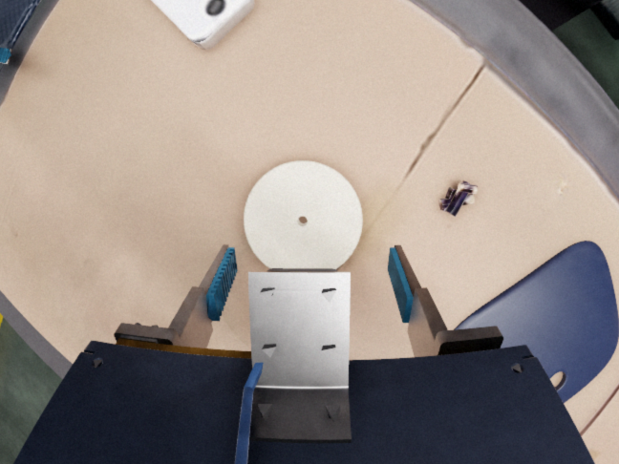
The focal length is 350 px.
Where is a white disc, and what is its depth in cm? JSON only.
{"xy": [326, 206], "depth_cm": 29.8}
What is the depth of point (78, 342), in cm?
33.2
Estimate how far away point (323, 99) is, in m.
0.30
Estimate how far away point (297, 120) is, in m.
0.31
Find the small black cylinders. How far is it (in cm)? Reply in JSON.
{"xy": [451, 200], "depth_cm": 30.4}
